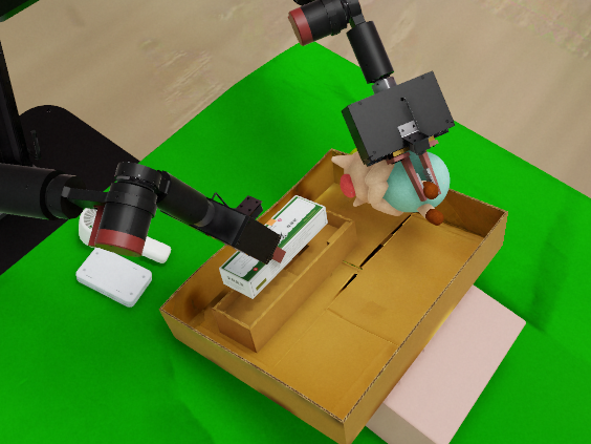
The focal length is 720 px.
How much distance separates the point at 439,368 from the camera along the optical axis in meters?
1.061

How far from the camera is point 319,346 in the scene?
3.546 ft

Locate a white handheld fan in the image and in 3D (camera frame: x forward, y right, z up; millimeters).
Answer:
[150,248], at (1198, -240, -43)

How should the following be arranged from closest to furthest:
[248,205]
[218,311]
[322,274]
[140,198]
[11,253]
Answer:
[140,198]
[248,205]
[218,311]
[322,274]
[11,253]

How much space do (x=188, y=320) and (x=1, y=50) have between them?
721mm

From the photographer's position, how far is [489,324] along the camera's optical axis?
3.658ft

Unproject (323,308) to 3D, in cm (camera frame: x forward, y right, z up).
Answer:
(114.0, 4.4, -13.5)

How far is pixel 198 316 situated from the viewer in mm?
1163

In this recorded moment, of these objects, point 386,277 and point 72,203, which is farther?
point 386,277

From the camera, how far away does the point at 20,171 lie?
84.9 centimetres

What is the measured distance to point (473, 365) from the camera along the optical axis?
3.514ft

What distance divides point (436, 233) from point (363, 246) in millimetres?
125

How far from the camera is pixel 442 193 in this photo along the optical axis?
3.630 feet

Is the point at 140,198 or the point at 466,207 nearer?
the point at 140,198

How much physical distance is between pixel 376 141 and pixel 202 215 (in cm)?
28.5

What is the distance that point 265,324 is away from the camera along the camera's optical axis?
108.0 cm

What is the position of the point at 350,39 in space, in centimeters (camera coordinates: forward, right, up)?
(105.4, 8.0, 26.6)

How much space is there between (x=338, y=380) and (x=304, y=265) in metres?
0.215
